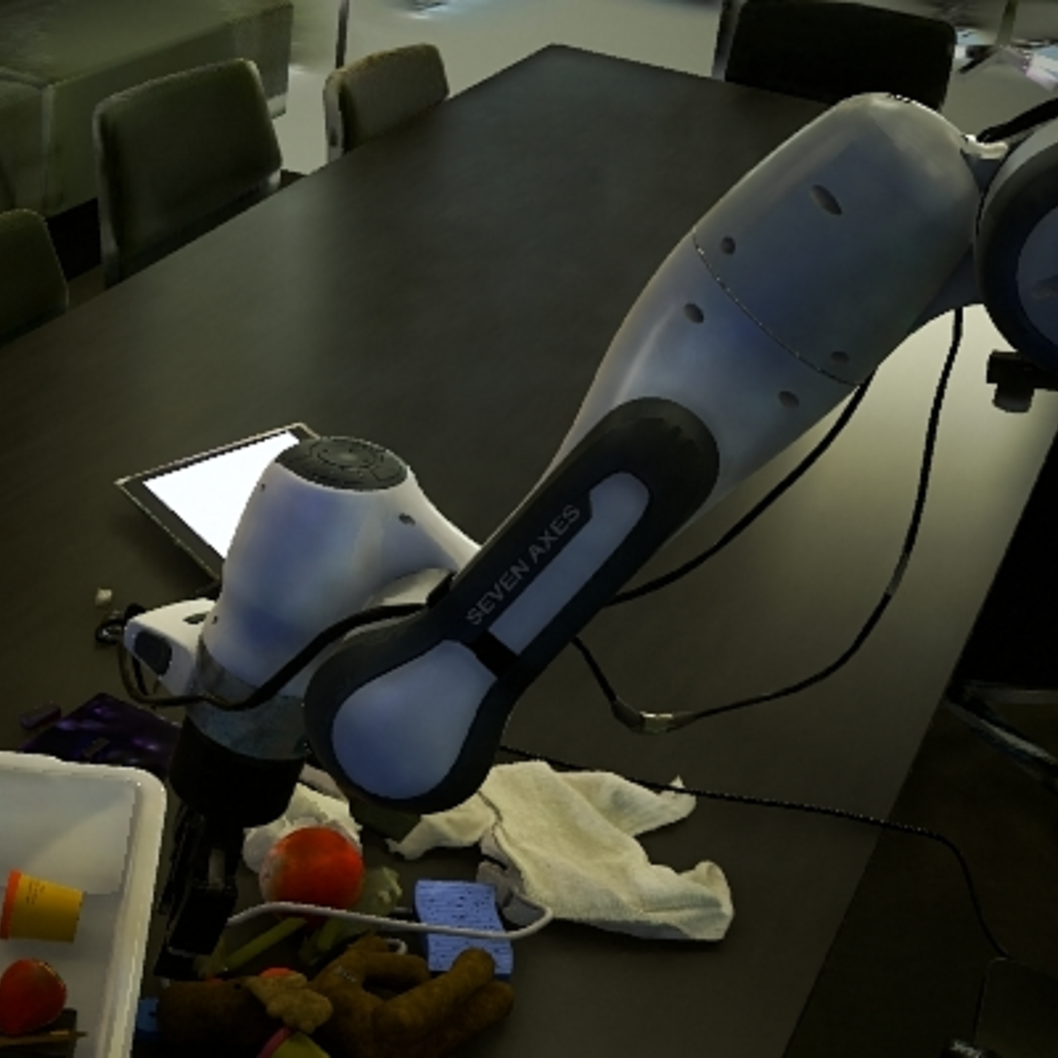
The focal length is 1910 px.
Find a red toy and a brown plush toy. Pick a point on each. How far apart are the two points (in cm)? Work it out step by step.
Red toy: pixel (27, 1003), depth ≈ 126.5 cm
Brown plush toy: pixel (403, 1030), depth ≈ 127.8 cm
Gap across the image ≈ 25.0 cm
Depth gap = 127.8 - 126.5 = 1.3 cm
Straight-line distance = √(gap across the image² + depth gap²) = √(25.0² + 1.3²) = 25.0 cm
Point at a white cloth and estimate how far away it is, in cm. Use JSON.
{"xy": [522, 810], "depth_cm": 155.9}
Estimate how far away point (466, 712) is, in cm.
92.5
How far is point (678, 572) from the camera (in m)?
0.987
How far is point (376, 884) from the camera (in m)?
1.436
